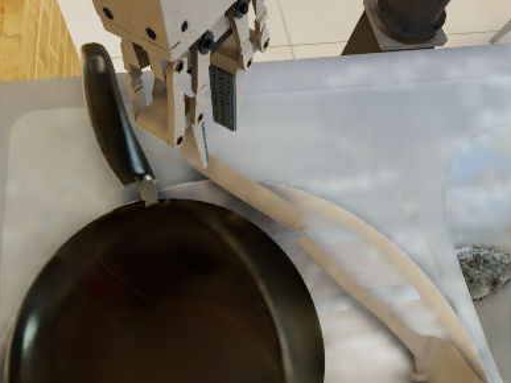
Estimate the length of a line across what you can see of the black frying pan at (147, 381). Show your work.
True size ≈ 20.1 cm
Edge pixels: (42, 269), (323, 339)
Size in pixels = √((323 - 42)² + (339 - 269)²) = 290 px
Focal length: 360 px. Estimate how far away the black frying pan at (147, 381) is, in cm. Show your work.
Distance = focal length × true size / size in pixels = 360 × 20.1 / 290 = 25.0 cm
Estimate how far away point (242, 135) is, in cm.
33.4
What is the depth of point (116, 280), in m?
0.272
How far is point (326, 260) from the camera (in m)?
0.272
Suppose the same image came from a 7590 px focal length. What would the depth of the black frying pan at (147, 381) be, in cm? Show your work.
Distance = focal length × true size / size in pixels = 7590 × 20.1 / 290 = 526.1 cm
